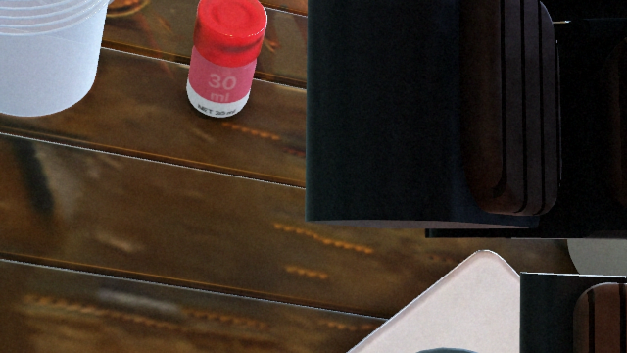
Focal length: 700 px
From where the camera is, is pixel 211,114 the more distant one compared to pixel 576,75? yes
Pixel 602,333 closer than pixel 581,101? no
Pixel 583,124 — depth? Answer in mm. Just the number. 65
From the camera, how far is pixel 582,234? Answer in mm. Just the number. 65
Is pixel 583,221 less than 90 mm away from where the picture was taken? yes
